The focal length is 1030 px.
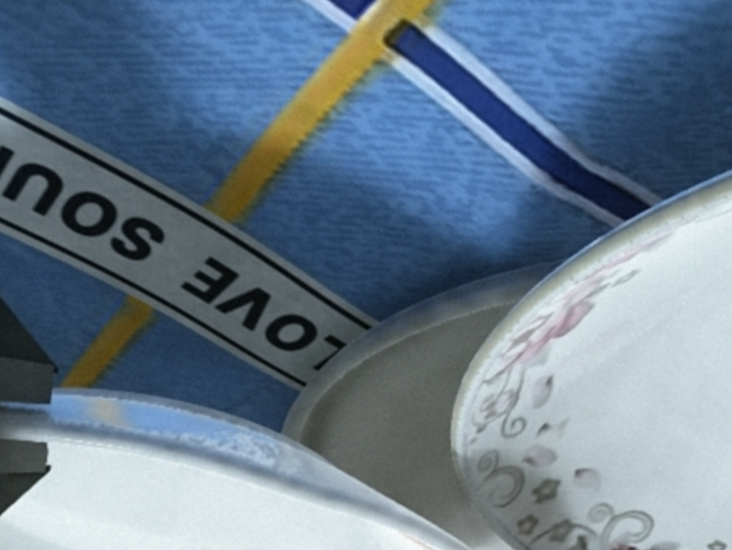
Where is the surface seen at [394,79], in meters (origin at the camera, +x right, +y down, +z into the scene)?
(0.005, -0.031, 0.165)

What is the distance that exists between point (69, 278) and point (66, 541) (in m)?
0.073

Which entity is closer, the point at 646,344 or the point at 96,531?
the point at 646,344

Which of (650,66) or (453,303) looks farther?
(453,303)

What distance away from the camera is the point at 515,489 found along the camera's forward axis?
0.624 ft

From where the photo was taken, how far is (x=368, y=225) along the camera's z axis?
19.4 cm

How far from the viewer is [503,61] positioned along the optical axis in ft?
0.515

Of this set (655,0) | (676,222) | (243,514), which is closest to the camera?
(676,222)

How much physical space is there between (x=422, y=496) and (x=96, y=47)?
15.3 centimetres

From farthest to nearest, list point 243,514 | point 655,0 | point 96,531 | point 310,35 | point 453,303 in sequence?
point 96,531 > point 243,514 > point 453,303 > point 310,35 > point 655,0

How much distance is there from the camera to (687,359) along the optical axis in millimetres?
181

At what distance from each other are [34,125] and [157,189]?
24 mm

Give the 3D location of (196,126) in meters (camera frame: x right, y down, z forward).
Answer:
(-0.030, -0.026, 0.184)

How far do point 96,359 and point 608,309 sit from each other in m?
0.141

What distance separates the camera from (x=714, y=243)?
14.7 cm

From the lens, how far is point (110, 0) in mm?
166

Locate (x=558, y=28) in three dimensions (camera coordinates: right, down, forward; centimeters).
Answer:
(2.8, -3.6, 15.0)

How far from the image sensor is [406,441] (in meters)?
0.253

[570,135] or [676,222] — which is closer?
[676,222]

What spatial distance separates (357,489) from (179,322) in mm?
84

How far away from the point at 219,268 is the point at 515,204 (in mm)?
67

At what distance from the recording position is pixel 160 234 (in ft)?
0.689

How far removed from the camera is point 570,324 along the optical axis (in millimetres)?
155
